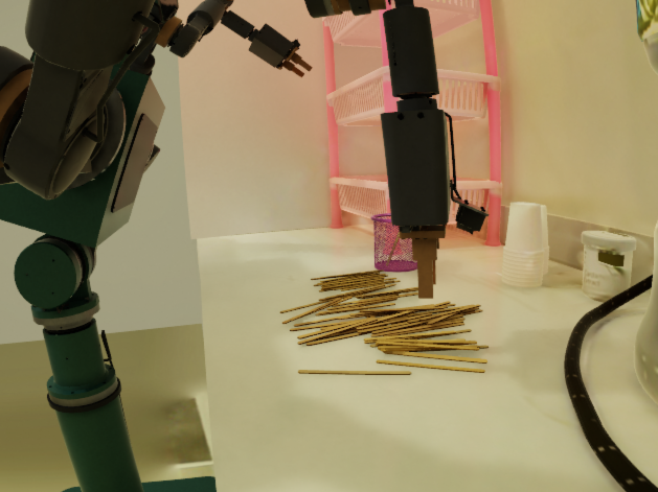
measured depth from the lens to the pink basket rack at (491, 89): 94 cm
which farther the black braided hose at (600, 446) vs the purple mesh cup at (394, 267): The purple mesh cup
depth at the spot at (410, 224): 35 cm
